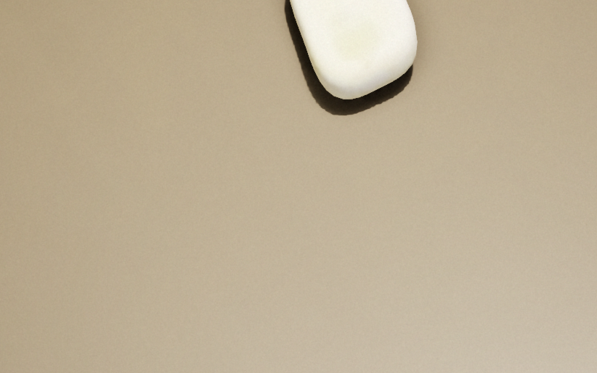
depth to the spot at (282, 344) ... 426 millimetres
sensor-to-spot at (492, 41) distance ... 445 millimetres
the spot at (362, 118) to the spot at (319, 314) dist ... 35 millimetres
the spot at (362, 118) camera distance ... 440 millimetres
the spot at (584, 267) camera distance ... 429 millimetres
